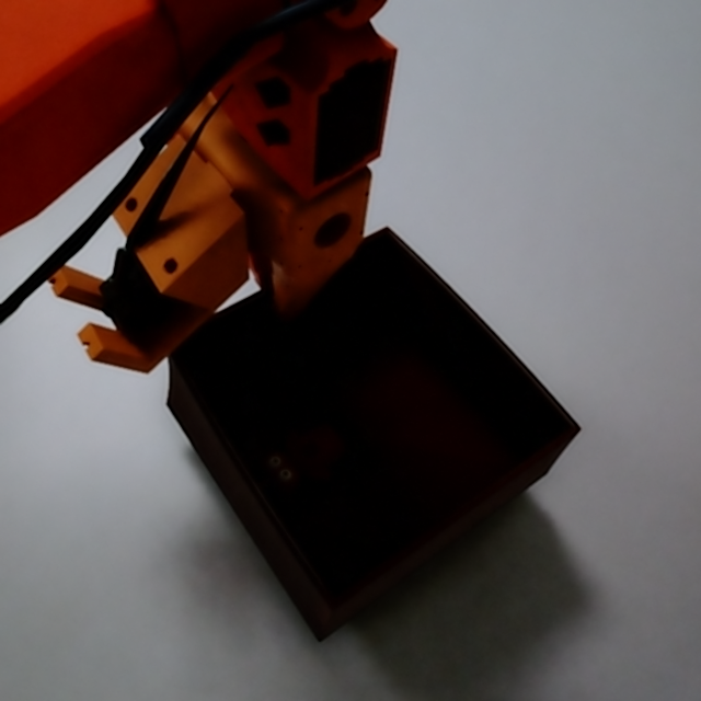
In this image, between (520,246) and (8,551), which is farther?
(520,246)

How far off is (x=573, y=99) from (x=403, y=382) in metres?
0.266

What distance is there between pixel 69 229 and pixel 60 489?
14.8 cm

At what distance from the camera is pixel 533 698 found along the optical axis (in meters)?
0.291

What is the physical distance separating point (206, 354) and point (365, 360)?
7.5cm

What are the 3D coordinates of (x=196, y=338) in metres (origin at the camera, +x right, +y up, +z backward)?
(-0.061, 0.005, -0.287)

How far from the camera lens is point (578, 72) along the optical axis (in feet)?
1.630

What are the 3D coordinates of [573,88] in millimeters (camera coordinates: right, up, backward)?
(150, 176, -488)

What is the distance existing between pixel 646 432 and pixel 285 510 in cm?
18.4

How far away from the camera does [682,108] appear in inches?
19.15

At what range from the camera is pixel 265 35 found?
15.2cm

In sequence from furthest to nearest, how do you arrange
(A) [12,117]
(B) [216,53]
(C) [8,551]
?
(C) [8,551] → (B) [216,53] → (A) [12,117]

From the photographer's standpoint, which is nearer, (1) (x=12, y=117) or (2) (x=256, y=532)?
(1) (x=12, y=117)

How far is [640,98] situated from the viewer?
1.603 feet

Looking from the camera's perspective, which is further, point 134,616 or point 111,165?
point 111,165

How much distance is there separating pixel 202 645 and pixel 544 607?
144 millimetres

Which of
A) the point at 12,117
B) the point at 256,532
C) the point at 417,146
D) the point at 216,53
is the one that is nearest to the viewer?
the point at 12,117

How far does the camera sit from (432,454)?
316 mm

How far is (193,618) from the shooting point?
0.970 ft

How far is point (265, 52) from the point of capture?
168 mm

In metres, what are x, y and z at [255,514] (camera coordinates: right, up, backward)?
(-0.035, -0.060, -0.267)

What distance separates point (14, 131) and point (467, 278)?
294mm

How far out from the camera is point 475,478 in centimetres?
31.1
